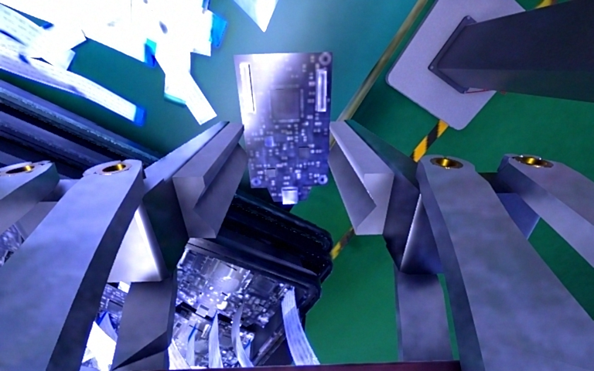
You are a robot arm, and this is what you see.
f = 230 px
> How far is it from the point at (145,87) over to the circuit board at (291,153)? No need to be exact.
My estimate is 15 cm.
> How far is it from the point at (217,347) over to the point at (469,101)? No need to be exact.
My estimate is 120 cm.
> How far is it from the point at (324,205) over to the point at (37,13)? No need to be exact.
My estimate is 115 cm.
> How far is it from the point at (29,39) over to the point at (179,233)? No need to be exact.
My estimate is 22 cm.
